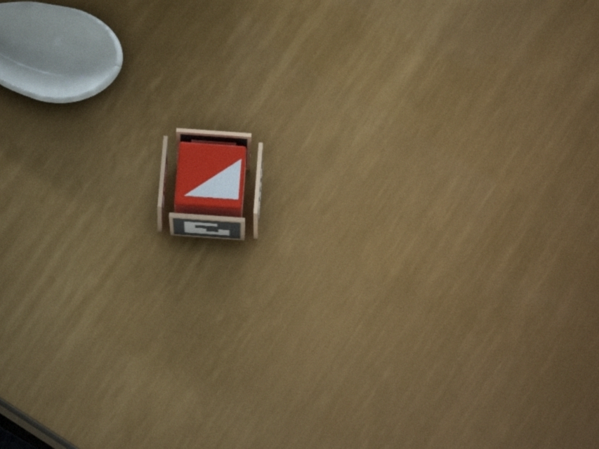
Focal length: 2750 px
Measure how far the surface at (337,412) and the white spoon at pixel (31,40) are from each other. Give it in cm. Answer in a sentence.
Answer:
The distance is about 18.8 centimetres.
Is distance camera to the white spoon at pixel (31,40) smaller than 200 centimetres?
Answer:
yep
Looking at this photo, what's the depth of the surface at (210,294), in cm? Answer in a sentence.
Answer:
I'd estimate 103.4 centimetres.
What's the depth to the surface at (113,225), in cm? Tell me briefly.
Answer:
104.2 centimetres from the camera.
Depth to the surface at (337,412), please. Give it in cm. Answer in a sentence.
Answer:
I'd say 102.0 centimetres.
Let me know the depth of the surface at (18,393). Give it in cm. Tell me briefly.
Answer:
101.9 centimetres from the camera.
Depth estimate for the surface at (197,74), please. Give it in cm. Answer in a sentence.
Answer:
It's about 106.3 centimetres away.
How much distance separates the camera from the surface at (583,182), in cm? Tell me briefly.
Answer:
105.3 centimetres or so.
